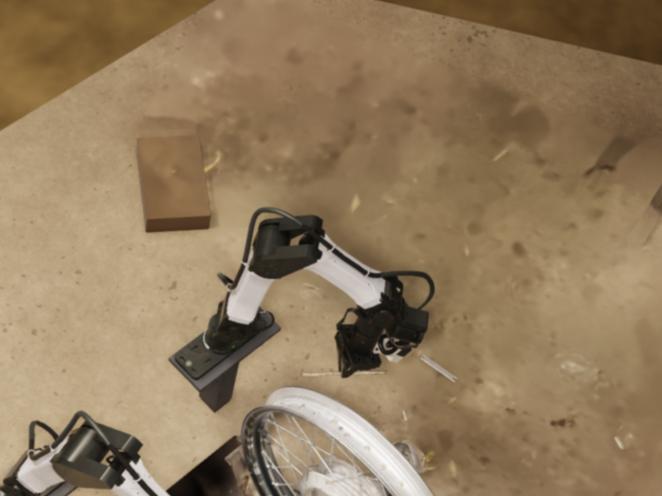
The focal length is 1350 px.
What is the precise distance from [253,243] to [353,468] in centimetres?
44.6

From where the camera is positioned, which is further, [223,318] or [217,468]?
[217,468]

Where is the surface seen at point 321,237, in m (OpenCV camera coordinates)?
(-0.017, -0.019, 2.376)

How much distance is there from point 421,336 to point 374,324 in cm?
10.6

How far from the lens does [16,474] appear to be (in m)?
2.339

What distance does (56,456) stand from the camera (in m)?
2.172

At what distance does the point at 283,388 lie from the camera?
2.395 meters

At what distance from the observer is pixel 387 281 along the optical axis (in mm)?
2494

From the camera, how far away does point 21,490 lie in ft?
7.754

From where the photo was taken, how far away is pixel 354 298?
2.481 m

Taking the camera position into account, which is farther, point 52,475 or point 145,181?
point 145,181

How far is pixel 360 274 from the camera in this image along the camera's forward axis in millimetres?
2445

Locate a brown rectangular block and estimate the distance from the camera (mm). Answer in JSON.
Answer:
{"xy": [165, 182], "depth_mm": 3167}

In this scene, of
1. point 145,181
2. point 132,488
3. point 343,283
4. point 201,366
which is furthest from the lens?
point 145,181

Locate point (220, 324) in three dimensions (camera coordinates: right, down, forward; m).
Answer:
(-0.213, 0.147, 2.600)

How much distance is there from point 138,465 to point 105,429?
0.270 feet

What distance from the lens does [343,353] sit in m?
2.634

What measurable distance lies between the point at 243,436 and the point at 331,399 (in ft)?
0.949
